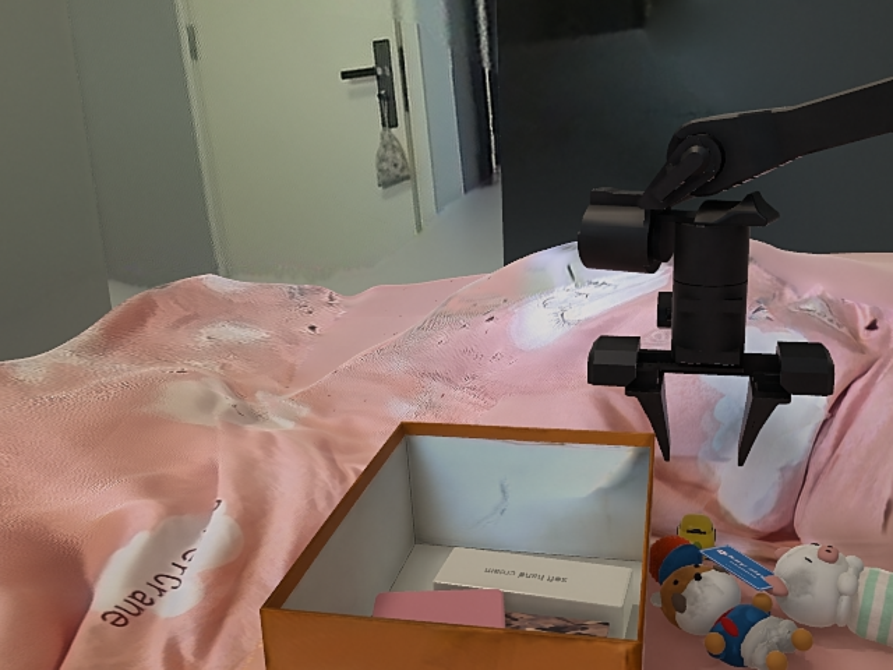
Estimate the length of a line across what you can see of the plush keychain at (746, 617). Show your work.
Physical span ~ 10.5 cm
Edges: (669, 554), (789, 653)
Apparent span = sqrt((789 - 669)**2 + (653 - 554)**2) = 156 px
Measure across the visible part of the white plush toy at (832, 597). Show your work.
Physical span ~ 5.3 cm
Edges: (825, 626), (843, 555)
Apparent span = sqrt((843 - 825)**2 + (626 - 555)**2) = 73 px
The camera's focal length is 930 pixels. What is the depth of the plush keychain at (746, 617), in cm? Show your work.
Distance = focal length * physical span / apparent span = 930 * 10.5 / 156 = 62.6 cm
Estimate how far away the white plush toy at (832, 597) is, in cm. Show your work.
Distance = focal length * physical span / apparent span = 930 * 5.3 / 73 = 67.5 cm
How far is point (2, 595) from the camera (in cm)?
69.9
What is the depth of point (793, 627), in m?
0.622
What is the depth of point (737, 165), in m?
0.669
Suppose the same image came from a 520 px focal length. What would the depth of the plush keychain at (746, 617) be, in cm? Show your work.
Distance = focal length * physical span / apparent span = 520 * 10.5 / 156 = 35.0 cm
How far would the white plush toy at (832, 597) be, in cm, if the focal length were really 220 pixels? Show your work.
Distance = focal length * physical span / apparent span = 220 * 5.3 / 73 = 16.0 cm
